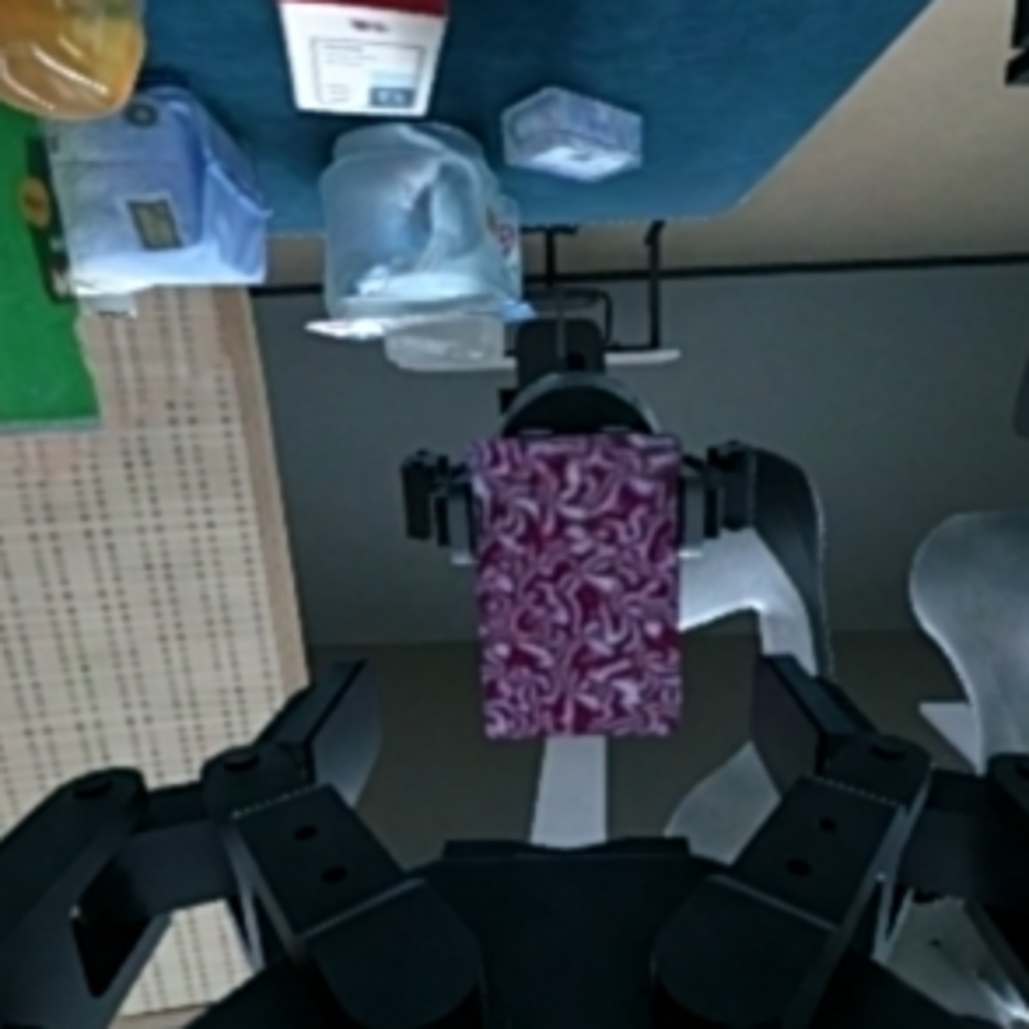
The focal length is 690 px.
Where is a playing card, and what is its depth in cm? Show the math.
Pixel: (540, 642)
Opposite edges: (573, 438), (582, 734)
Size in pixels = √((582 - 573)² + (734 - 438)²) = 296 px
Real size ≈ 8.6 cm
Distance = focal length · real size / size in pixels = 690 · 8.6 / 296 = 20.0 cm
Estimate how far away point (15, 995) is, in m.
0.07
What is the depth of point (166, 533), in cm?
91.3
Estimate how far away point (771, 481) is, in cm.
40.6
